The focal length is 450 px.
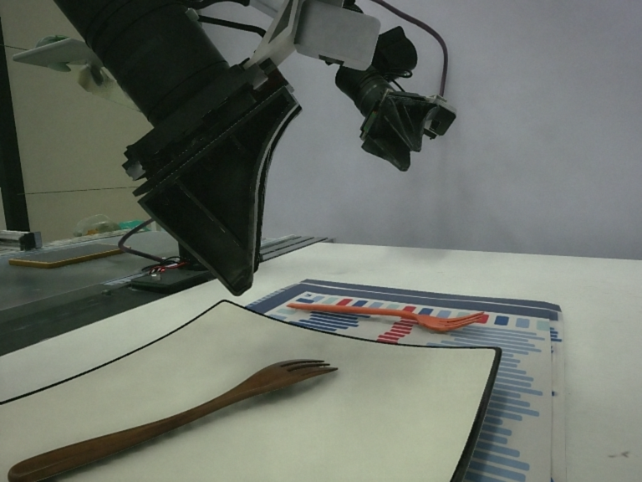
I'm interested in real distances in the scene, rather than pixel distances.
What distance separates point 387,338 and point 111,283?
15.43 inches

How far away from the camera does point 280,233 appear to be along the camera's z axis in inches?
37.43

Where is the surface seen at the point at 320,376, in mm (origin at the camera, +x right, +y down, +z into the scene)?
(0, 80, 269)

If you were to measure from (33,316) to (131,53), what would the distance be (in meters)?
0.333

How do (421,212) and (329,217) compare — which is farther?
(329,217)

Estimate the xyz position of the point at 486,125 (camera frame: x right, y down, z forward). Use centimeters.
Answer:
(26.8, -18.8, 73.4)

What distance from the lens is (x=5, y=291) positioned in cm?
54.8

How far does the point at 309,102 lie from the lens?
0.871m

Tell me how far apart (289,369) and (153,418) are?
2.93 inches

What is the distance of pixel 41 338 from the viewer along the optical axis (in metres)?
0.397

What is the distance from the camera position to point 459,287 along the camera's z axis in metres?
0.502

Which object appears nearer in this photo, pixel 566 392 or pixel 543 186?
pixel 566 392

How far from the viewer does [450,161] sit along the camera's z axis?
76.9 centimetres

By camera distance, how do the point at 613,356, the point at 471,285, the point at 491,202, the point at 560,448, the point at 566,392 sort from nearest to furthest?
1. the point at 560,448
2. the point at 566,392
3. the point at 613,356
4. the point at 471,285
5. the point at 491,202

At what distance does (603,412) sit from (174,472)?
224 mm

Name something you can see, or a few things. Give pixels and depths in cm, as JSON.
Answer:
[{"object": "black rectangular slab", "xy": [94, 251], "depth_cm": 74.9}, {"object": "orange utensil", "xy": [460, 322], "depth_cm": 36.3}, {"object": "dark brown utensil", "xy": [71, 453], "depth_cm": 18.8}]

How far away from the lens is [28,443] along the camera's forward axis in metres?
0.204

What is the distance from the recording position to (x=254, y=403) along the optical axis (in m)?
0.243
